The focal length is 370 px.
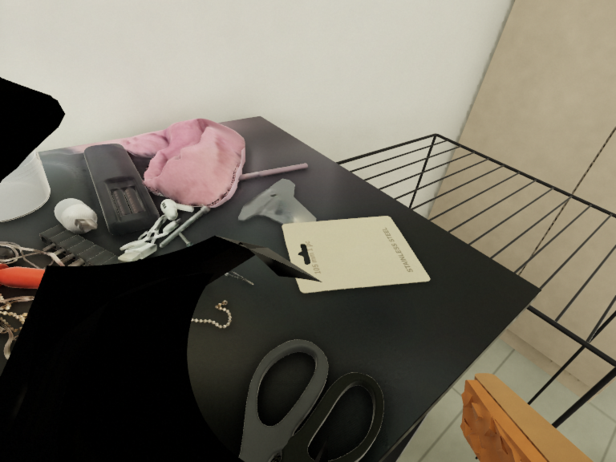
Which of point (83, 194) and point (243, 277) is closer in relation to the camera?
point (243, 277)

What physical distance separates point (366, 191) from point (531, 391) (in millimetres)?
1083

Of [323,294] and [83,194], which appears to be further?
[83,194]

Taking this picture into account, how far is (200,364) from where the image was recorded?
24.2 centimetres

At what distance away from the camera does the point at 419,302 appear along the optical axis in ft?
1.028

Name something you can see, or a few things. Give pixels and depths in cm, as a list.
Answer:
- pink cloth (212, 164): 38.6 cm
- dark-handled scissors (260, 439): 20.0 cm
- beige cardboard tag (329, 249): 34.9 cm
- thin pinkish rod (291, 168): 46.5 cm
- dark grey remote control (106, 166): 39.3 cm

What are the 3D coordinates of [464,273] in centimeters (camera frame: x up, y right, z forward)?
(-4.0, 15.1, 35.3)

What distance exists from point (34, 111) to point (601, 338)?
1353mm

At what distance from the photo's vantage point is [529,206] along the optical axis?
1.067 m

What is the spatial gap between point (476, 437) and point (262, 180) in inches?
15.53

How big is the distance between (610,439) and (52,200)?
1458 mm

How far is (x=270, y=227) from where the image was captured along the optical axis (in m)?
0.371

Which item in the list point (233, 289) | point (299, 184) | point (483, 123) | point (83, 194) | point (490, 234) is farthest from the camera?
point (490, 234)

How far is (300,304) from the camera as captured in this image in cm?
29.5

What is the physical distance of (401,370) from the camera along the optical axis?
0.258 m

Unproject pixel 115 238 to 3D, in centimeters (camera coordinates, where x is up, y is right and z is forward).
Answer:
(-0.7, -17.2, 32.8)

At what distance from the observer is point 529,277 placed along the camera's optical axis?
3.717ft

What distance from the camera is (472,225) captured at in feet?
4.009
